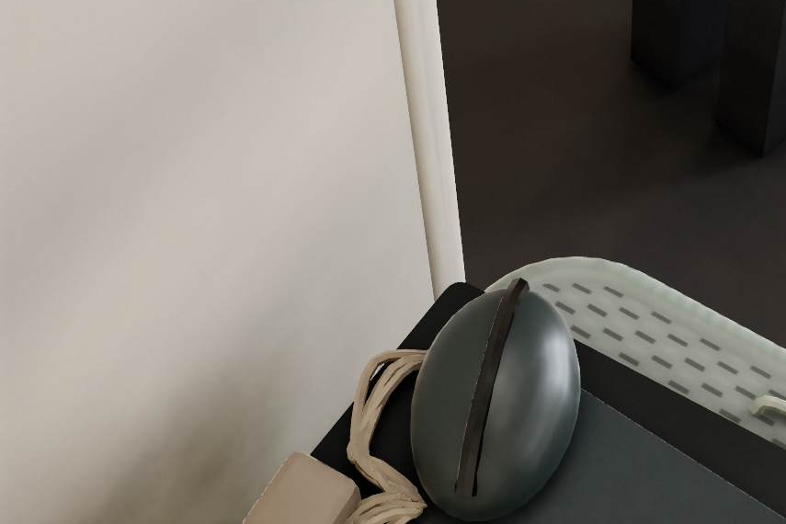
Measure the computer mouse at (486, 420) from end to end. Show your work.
True size ≈ 9.1 cm
Opposite edges: (442, 509), (547, 299)
Size in pixels = √((547 - 442)² + (509 - 299)²) = 235 px
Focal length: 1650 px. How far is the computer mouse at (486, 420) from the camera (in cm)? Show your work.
Depth = focal length × true size / size in pixels = 1650 × 9.1 / 235 = 63.9 cm
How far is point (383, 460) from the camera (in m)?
0.641
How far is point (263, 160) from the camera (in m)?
0.621
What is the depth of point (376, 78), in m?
0.666
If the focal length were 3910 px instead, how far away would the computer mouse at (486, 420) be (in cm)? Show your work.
Depth = focal length × true size / size in pixels = 3910 × 9.1 / 235 = 151.4 cm
